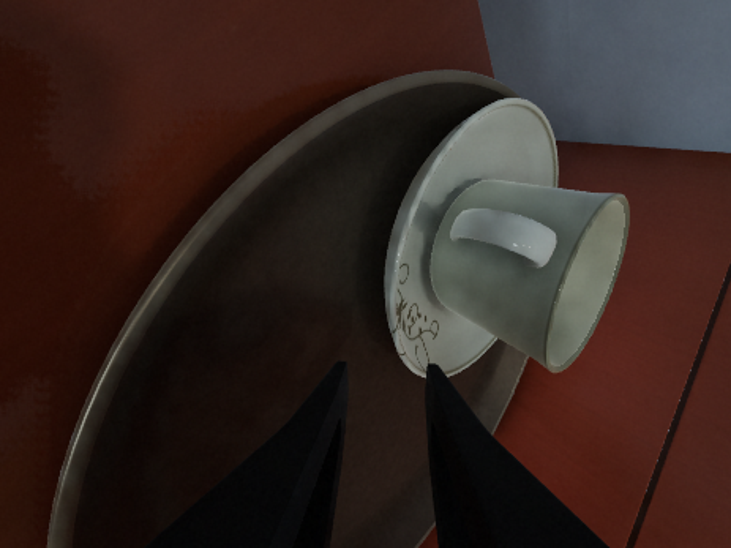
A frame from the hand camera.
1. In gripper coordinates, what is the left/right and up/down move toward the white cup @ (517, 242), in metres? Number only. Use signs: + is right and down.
[+0.036, -0.041]
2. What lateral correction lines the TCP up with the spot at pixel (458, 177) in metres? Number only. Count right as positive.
+0.032
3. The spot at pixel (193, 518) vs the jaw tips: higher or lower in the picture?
Lower
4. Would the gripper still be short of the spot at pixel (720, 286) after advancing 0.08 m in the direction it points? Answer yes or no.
Yes
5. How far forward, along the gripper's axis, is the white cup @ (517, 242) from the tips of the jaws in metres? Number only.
0.010
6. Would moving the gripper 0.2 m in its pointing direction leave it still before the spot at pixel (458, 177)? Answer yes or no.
No
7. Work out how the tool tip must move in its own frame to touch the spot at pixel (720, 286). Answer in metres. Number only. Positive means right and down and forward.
[+0.256, +0.055, +0.154]
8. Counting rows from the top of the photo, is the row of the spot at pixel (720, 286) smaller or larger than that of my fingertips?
Smaller
